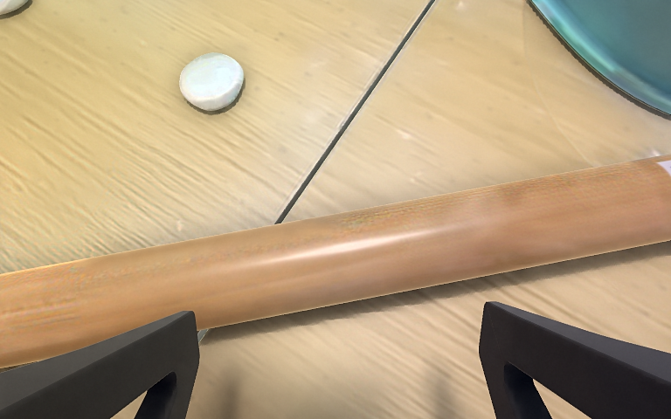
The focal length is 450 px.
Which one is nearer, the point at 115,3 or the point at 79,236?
the point at 79,236

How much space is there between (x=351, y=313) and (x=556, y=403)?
76mm

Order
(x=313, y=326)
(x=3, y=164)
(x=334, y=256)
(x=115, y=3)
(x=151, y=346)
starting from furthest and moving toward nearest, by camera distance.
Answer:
(x=115, y=3)
(x=3, y=164)
(x=313, y=326)
(x=334, y=256)
(x=151, y=346)

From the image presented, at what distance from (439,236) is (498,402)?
5.7cm

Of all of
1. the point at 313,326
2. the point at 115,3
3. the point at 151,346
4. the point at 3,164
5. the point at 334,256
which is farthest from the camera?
the point at 115,3

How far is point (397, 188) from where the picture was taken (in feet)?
0.585

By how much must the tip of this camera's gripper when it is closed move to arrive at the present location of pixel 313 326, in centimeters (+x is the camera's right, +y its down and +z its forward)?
(-0.9, 1.4, 5.8)

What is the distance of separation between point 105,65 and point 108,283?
0.364 ft

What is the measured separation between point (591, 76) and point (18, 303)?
231 millimetres

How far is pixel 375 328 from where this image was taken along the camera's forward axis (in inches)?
6.37

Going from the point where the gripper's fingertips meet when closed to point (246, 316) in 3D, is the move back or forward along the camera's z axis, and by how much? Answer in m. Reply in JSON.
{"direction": "forward", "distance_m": 0.038}

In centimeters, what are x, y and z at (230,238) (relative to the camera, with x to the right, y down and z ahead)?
(-3.4, 0.9, 14.5)

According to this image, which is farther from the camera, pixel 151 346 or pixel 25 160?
pixel 25 160

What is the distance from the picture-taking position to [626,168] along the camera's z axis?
0.492 feet

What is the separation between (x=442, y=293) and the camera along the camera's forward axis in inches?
6.52

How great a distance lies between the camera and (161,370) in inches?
3.30

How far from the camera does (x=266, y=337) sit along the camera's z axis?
161 mm

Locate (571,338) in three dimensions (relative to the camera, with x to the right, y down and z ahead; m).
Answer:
(0.035, 0.019, 0.067)

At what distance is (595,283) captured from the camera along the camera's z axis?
16.6 cm

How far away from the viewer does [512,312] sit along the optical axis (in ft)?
0.283

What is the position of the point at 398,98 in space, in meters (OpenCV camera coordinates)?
(0.027, -0.048, 0.191)

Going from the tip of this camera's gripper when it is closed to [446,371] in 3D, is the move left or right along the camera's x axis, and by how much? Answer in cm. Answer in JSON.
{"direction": "right", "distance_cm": 3.9}

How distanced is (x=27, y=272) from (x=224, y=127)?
8.8 cm

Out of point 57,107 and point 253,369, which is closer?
point 253,369

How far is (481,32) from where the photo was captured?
0.659 ft

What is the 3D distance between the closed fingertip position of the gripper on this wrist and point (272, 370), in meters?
0.065
